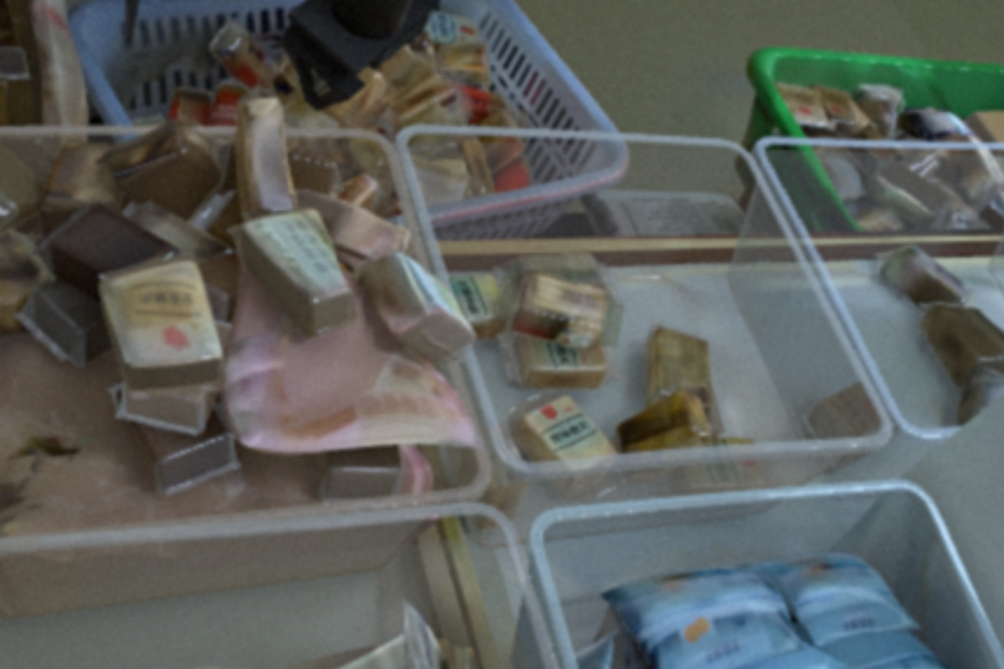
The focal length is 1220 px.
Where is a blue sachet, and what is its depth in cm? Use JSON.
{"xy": [714, 623], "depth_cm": 75.9}
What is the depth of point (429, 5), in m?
0.941
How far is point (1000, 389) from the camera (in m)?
1.069
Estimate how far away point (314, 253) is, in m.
0.704
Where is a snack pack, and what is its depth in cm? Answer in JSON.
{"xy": [186, 352], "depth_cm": 64.2}
